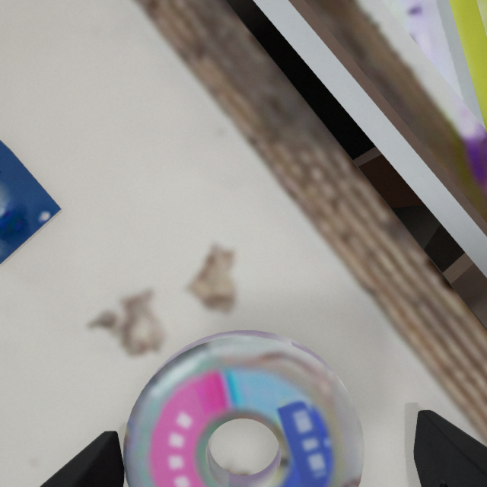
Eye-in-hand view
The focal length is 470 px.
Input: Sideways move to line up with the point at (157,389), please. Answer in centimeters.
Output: left by 2.6cm
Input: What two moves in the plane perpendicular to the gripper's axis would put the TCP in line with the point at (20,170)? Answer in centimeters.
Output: left by 6.1cm; up by 5.7cm
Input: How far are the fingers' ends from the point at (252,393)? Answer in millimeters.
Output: roughly 11mm
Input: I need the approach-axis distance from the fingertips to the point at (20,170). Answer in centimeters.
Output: roughly 3.0cm
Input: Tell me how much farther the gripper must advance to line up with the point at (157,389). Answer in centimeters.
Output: roughly 0.6cm
